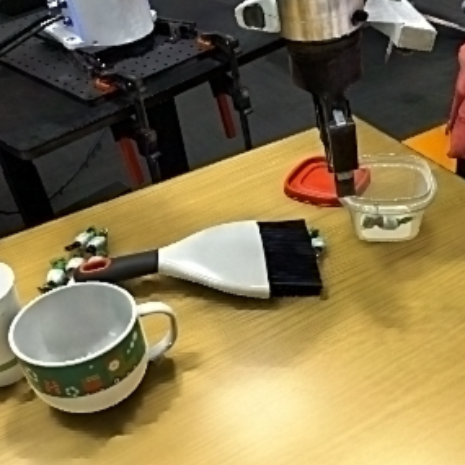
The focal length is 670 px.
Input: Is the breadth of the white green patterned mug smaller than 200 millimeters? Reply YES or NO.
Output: YES
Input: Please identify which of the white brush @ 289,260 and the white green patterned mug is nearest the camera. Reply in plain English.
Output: The white green patterned mug is the nearer one.
